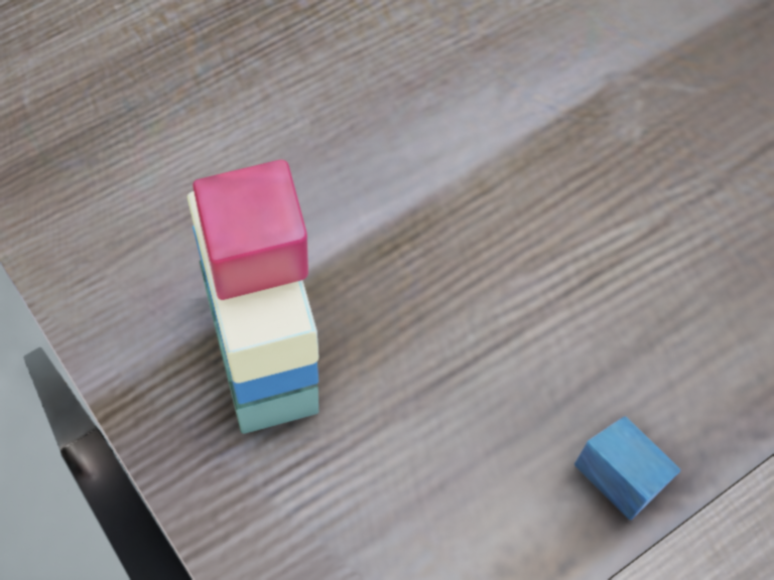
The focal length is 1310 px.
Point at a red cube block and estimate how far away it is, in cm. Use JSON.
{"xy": [237, 230], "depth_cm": 39.3}
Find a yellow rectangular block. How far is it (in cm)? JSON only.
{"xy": [255, 345], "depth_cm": 41.1}
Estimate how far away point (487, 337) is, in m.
0.51
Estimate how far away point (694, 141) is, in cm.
54.9
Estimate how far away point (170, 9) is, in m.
0.57
